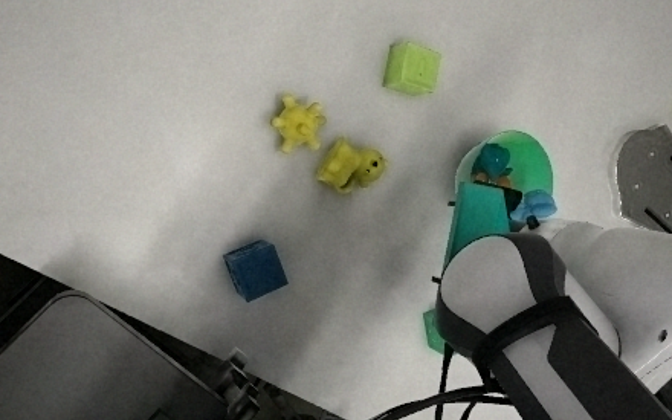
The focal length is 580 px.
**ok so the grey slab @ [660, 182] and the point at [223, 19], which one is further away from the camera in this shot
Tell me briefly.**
The grey slab @ [660, 182].

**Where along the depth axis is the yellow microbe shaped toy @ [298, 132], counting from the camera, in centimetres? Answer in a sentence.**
It's roughly 71.3 centimetres from the lens.

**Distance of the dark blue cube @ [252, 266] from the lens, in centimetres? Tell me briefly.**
Estimated at 70.8 centimetres.

